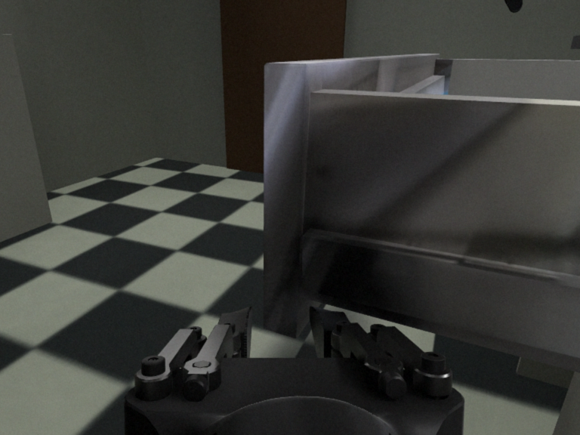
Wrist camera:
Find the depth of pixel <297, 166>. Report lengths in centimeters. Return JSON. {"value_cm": 18.4}
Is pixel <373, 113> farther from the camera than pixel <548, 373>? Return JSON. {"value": false}
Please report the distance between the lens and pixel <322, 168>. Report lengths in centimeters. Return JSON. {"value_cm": 18.4}
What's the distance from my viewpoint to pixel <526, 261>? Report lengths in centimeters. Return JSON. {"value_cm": 16.1}
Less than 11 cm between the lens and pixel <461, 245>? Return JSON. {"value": false}
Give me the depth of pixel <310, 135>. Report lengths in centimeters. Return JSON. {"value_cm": 18.1}
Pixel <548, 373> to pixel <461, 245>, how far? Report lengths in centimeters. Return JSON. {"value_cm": 123.1}
